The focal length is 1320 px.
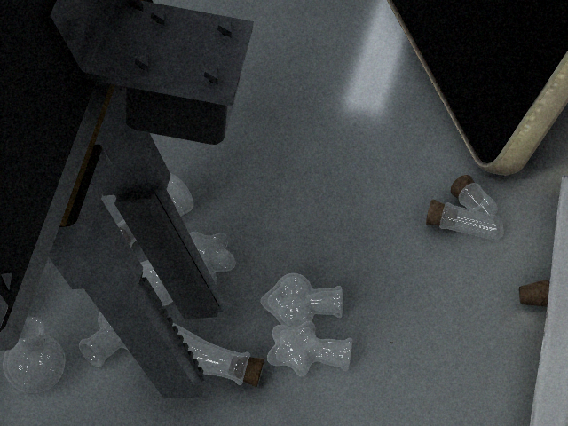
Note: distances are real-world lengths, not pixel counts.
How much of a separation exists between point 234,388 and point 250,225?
69 millimetres

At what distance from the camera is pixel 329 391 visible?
402mm

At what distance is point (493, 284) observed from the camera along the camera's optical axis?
0.434 m

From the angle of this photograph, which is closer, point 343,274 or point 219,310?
point 219,310

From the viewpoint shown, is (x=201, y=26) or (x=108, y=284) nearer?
(x=201, y=26)

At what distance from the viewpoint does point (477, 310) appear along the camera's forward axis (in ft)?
1.397

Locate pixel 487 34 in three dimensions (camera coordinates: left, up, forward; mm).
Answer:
(-73, 64, 474)

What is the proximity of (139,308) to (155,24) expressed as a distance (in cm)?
8.2

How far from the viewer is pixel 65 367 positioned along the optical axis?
0.405 m

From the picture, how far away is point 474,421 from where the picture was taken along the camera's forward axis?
15.56 inches

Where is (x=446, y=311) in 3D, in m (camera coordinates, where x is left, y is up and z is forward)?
(-0.053, -0.032, 0.425)

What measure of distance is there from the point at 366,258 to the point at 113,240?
13.0 centimetres

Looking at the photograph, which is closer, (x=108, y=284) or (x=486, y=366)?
(x=108, y=284)

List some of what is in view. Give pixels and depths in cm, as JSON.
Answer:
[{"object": "small clear bottle", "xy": [297, 351], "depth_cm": 40.0}, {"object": "small round bottle", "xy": [40, 371], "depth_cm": 38.8}]

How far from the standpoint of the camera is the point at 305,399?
0.399 metres

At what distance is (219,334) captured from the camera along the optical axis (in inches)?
16.39

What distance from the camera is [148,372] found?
37.7 centimetres

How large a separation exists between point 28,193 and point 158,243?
0.351 feet
